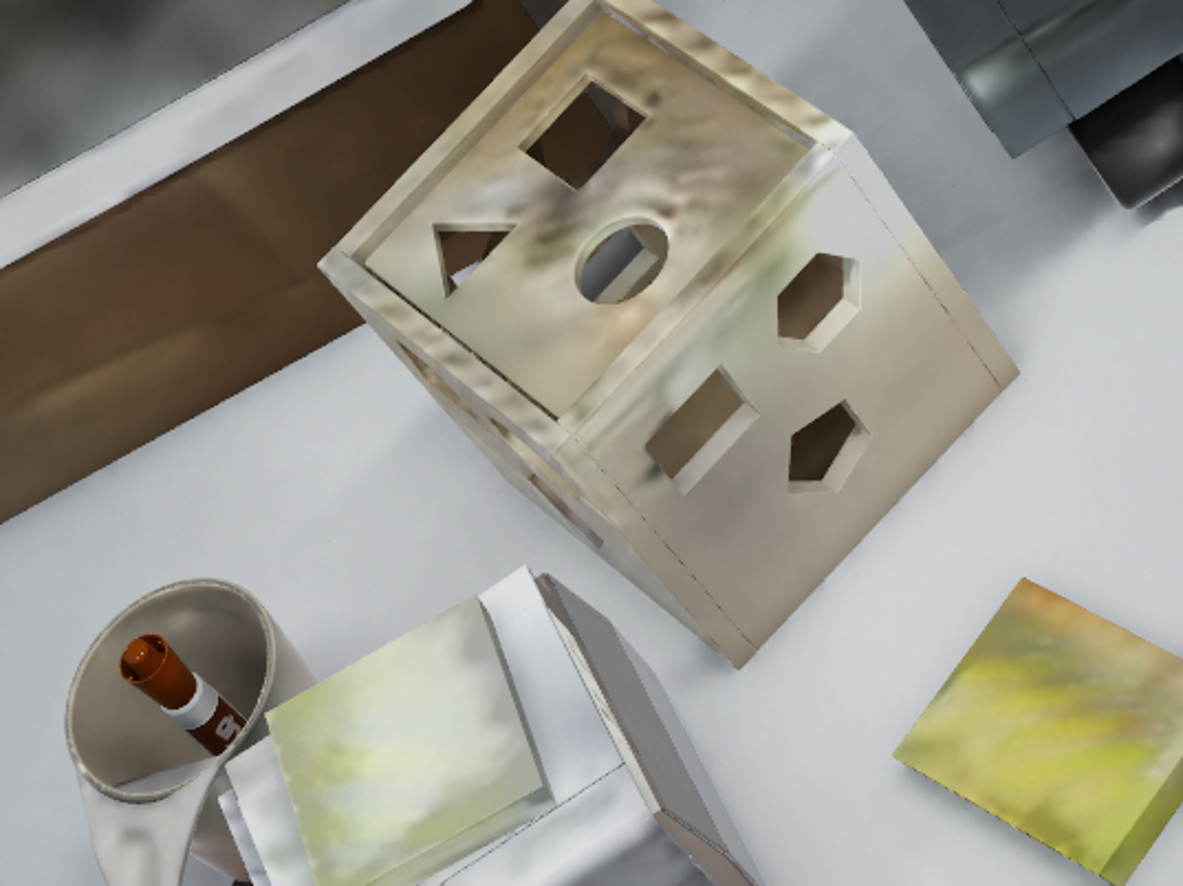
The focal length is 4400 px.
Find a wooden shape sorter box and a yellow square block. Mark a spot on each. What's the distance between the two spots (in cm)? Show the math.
Wooden shape sorter box: pixel (761, 444), depth ~ 144.7 cm
Yellow square block: pixel (1045, 682), depth ~ 141.5 cm
Difference across the image ~ 11.7 cm
Depth difference = 144.7 - 141.5 = 3.2 cm
Distance = sqrt(difference across the image**2 + depth difference**2) = sqrt(11.7**2 + 3.2**2) = 12.1 cm
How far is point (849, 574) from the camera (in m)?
1.494
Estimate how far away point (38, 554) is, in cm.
168.5
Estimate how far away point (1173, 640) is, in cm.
141.6
